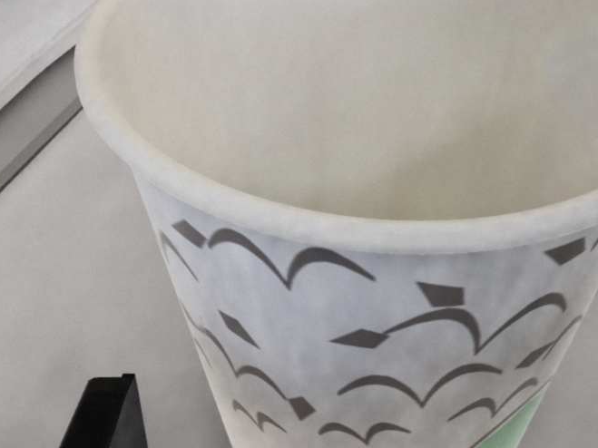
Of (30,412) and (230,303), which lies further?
(30,412)

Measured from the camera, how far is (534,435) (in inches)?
7.57

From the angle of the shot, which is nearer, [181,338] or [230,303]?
[230,303]

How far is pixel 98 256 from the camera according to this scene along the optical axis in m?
0.241

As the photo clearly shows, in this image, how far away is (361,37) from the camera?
0.513 ft

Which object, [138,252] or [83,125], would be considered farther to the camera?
[83,125]

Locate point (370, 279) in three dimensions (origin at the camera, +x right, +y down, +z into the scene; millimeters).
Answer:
(8, 6, 90)

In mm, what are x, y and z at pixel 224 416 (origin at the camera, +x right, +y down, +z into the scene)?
(-14, 36, 149)

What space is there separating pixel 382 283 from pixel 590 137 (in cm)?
6.5

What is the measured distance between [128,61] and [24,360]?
11.9 centimetres

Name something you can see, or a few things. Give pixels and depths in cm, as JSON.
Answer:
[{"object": "paper cup", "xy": [370, 68], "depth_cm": 16.0}]

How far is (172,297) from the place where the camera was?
228 mm

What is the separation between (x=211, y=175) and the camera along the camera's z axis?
0.510 feet

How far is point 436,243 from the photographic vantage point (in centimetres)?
8.0

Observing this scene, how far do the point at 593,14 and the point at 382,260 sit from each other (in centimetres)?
7.0

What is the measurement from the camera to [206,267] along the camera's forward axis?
0.104 meters

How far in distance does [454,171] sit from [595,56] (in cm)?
4.5

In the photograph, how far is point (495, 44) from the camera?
148mm
